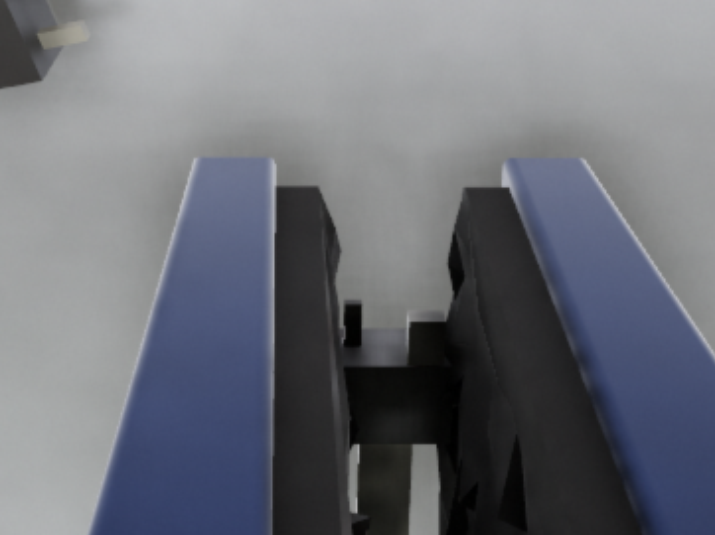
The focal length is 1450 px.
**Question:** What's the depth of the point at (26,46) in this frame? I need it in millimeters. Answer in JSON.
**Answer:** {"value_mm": 63}

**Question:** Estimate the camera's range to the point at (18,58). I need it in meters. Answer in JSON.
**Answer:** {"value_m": 0.064}

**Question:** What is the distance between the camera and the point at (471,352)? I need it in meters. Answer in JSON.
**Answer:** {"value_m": 0.061}

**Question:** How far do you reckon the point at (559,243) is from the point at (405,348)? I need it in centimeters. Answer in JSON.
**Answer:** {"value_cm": 1.2}

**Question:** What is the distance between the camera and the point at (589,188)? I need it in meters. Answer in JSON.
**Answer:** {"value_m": 0.063}

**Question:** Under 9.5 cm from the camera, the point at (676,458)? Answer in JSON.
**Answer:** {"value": true}

